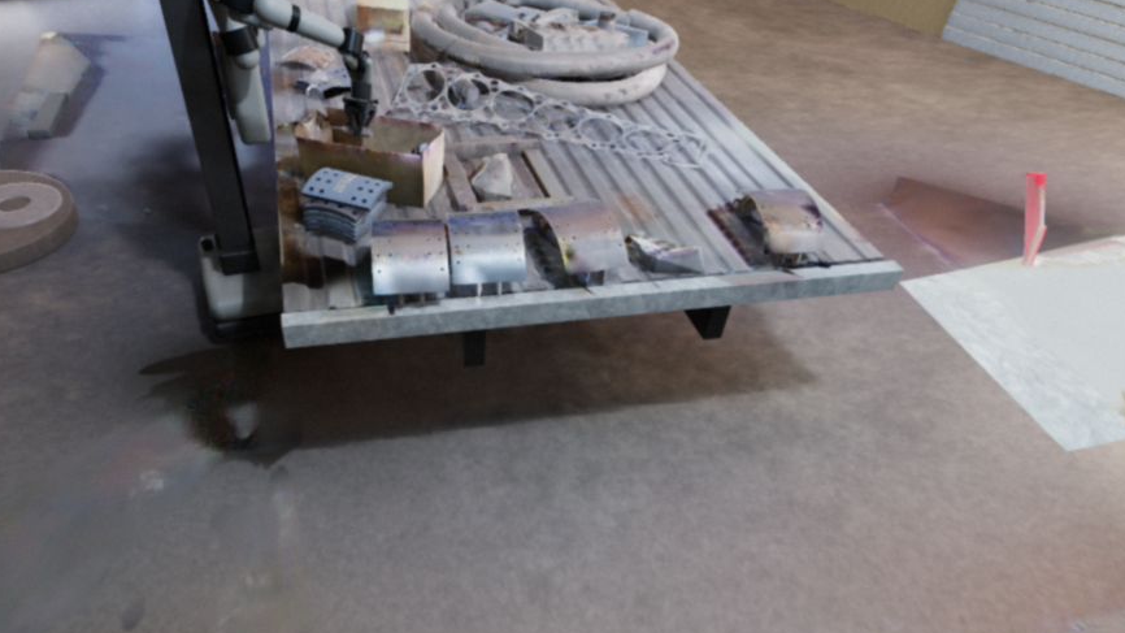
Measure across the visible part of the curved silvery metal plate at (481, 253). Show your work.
Actual size ≈ 18.4 cm
Opposite edges: (451, 256), (524, 250)
Size in the image = √((524 - 451)² + (256 - 250)²) = 73 px
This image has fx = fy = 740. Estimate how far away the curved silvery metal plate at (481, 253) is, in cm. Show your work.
Distance = focal length × actual size / size in the image = 740 × 18.4 / 73 = 186.5 cm
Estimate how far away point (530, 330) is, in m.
2.827
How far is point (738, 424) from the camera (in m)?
2.540
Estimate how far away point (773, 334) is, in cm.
292.1
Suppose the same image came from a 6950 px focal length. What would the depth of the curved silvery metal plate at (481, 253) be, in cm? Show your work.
Distance = focal length × actual size / size in the image = 6950 × 18.4 / 73 = 1751.8 cm
